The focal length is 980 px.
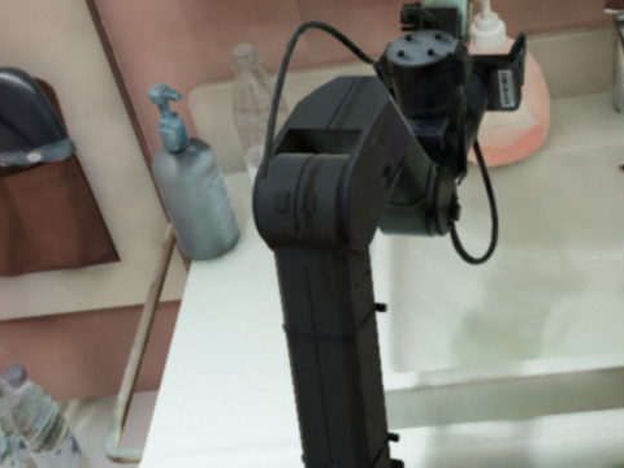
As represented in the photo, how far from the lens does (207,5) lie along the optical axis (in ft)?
3.735

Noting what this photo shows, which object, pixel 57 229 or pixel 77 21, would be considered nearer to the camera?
pixel 77 21

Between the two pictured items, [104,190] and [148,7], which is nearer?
[148,7]

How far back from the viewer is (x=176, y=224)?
1116mm

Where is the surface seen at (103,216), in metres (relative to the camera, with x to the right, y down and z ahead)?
(-0.282, -0.024, 1.334)

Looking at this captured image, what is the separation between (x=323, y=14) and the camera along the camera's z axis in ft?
3.723

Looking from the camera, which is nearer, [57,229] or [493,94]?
[493,94]

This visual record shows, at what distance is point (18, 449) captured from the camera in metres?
1.436

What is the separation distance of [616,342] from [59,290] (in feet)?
2.653

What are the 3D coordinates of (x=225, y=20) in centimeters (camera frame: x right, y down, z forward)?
(-10.1, -25.0, 114.8)

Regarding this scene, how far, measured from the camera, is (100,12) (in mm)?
1153

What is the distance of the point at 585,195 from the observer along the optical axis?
3.528 feet

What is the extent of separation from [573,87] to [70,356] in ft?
2.820

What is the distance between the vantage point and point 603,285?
3.436 ft

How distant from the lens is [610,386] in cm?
83.4

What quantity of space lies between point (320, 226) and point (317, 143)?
0.093 meters

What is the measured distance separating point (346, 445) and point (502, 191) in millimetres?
506

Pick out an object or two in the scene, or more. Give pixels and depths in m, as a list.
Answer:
- grey pump bottle (202, 178): 1.076 m
